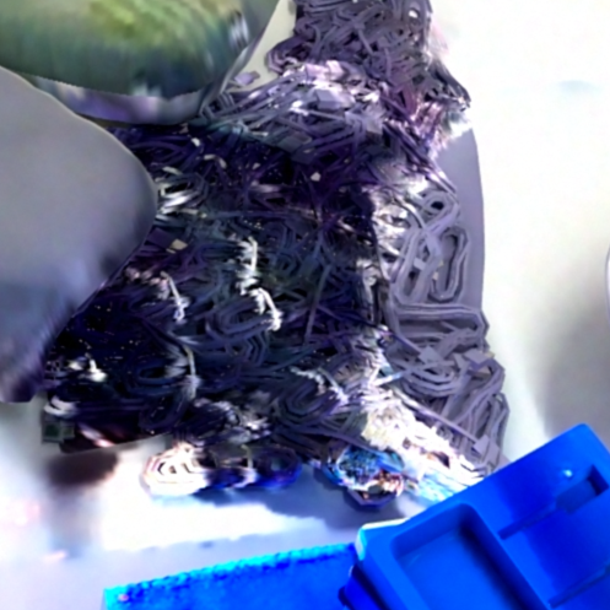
For this image, determine the depth of pixel <381, 416>. Give it in m.

0.88 m

Would pixel <428, 581> be more than 1 m from the camera in this shot? Yes or no?

No

camera to pixel <134, 356> distance pls
Give it in m.

0.88 m

How far from pixel <428, 581> is pixel <47, 266> in m?

0.36 m

What's the camera's distance to pixel <176, 160> in m?

0.97 m

